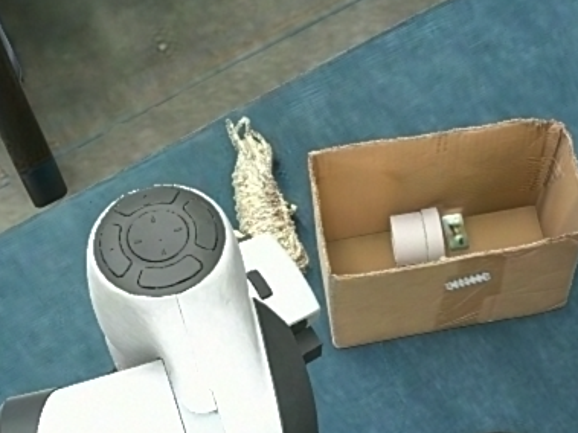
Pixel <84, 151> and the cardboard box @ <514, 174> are 1.19 m apart.
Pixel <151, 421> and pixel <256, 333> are 0.07 m apart.
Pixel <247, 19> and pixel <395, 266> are 1.22 m apart.
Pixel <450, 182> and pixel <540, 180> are 0.09 m apart.
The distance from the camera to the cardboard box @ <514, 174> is 1.24 m.
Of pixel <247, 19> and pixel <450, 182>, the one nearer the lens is pixel <450, 182>.
